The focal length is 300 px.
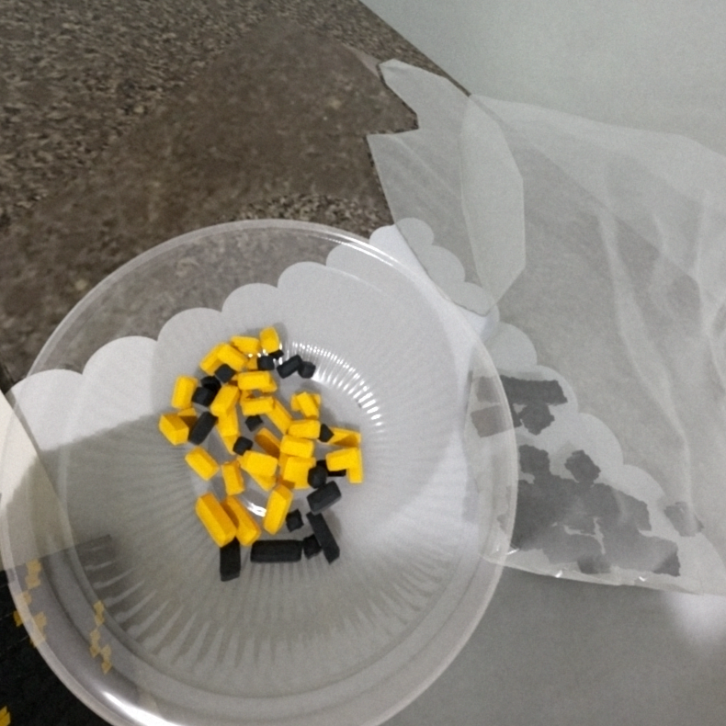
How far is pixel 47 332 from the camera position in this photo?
134 mm

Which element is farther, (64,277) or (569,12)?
(569,12)

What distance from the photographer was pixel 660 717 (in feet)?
0.562

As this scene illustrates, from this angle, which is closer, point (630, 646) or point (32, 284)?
point (32, 284)

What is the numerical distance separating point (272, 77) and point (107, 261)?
0.772 ft

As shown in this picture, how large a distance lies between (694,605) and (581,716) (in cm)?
9.0

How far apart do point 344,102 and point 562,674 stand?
1.365ft

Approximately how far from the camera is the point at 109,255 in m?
0.157

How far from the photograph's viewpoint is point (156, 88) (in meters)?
0.210

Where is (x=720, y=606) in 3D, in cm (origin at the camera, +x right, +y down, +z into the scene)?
(18.2, 12.7, 20.2)

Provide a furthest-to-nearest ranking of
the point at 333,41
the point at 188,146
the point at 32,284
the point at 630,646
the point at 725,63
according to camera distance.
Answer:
the point at 333,41 → the point at 725,63 → the point at 188,146 → the point at 630,646 → the point at 32,284

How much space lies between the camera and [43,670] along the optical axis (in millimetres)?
72

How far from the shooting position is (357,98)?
0.277 m

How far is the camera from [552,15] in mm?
266

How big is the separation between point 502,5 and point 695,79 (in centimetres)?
16.9

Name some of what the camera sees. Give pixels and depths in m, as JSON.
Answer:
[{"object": "clear plastic bag", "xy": [422, 219], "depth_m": 0.234}]

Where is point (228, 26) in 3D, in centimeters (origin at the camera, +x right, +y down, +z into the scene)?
(-14.2, -33.6, 26.3)

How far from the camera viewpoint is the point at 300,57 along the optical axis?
0.905 feet
